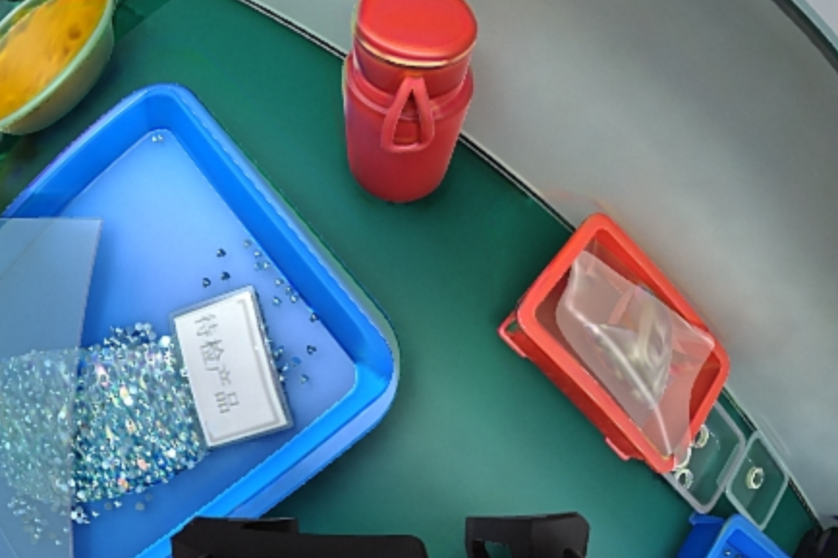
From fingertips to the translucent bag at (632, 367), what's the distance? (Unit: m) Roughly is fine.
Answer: 0.17
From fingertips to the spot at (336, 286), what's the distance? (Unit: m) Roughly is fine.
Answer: 0.14
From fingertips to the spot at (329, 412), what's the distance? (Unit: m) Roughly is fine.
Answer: 0.10
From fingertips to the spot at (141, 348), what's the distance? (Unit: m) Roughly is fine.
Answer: 0.20
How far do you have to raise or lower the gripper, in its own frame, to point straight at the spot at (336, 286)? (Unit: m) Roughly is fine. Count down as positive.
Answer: -0.12
